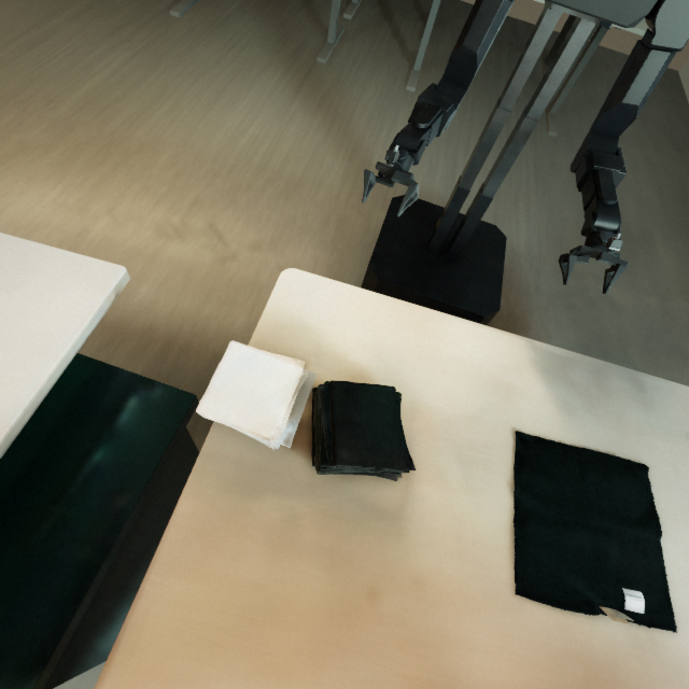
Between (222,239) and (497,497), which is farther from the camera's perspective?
(222,239)

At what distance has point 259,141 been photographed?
2410mm

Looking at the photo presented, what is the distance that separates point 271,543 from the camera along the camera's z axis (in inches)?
26.94

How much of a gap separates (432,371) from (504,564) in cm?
39.9

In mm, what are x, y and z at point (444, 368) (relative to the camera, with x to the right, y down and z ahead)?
(232, 56, 926)

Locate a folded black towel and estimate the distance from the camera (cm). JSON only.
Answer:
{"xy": [325, 424], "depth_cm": 70.2}

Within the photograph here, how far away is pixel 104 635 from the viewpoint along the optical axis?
2.912ft

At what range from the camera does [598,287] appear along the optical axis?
227.1 centimetres

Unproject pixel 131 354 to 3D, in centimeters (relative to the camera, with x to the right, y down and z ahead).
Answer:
(-84.9, 4.1, 158.9)

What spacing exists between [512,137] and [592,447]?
104.5cm

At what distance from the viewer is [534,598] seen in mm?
709

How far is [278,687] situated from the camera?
0.591 meters

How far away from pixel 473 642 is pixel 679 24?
138.0 cm

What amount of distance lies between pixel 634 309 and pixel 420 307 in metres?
1.891

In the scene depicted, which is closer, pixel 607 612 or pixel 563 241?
pixel 607 612

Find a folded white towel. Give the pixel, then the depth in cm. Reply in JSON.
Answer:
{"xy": [245, 382], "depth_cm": 72.1}

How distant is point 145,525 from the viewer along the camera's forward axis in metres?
0.902

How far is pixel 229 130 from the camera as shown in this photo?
94.95 inches

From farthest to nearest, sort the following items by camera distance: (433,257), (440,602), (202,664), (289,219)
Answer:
1. (289,219)
2. (433,257)
3. (440,602)
4. (202,664)
